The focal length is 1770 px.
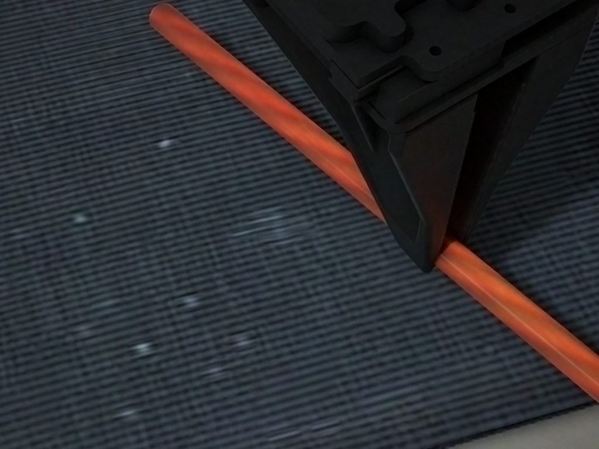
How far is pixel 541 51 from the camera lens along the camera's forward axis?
0.377 meters

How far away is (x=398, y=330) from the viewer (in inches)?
18.06

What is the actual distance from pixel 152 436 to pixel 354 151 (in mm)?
86

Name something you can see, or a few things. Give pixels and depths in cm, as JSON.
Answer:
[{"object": "red straw", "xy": [170, 24], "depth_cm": 50.1}]

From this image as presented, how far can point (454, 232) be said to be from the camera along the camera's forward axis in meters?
0.436

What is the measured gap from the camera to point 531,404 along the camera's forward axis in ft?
1.441

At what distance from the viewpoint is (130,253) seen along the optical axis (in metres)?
0.482

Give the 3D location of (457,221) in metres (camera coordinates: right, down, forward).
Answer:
(0.038, -0.001, 0.432)

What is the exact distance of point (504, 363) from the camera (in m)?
0.450

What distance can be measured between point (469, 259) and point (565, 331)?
3.2 cm

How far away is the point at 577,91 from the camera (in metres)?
0.525

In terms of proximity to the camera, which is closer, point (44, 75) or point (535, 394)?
point (535, 394)

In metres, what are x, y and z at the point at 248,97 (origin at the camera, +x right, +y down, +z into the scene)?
(-0.014, -0.034, 0.479)

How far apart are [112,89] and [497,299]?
16.2 cm

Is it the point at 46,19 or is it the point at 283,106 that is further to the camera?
the point at 46,19

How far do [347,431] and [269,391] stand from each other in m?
0.023

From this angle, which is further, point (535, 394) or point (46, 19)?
point (46, 19)

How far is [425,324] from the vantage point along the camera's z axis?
1.509 ft
